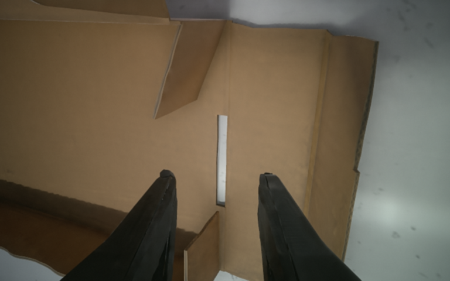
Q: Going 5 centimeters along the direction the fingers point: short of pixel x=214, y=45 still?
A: Yes
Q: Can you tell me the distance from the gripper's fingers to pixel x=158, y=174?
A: ~12.7 centimeters
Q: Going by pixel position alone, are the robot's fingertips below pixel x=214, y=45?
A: Yes
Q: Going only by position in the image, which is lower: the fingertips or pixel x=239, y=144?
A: The fingertips
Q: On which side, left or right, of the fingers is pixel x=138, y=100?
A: Left
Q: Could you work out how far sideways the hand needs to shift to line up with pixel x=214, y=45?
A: Left by 0.3 centimeters
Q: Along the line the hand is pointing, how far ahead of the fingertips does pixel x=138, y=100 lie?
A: ~10.8 centimeters
